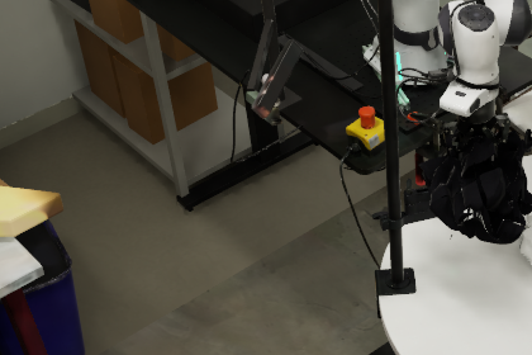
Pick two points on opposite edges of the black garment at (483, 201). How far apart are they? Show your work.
Actual size ≈ 21.0 cm
Edge pixels: (474, 137), (489, 241)
Size in the image = √((489 - 474)² + (241 - 137)²) = 105 px
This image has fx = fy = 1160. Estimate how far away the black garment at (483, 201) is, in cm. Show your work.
Depth = focal length × actual size / size in the image = 1160 × 21.0 / 105 = 232.0 cm
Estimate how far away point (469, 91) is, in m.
2.196
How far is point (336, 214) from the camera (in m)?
3.775
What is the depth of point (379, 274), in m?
2.538
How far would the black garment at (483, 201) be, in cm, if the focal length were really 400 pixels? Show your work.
Depth = focal length × actual size / size in the image = 400 × 21.0 / 105 = 80.0 cm
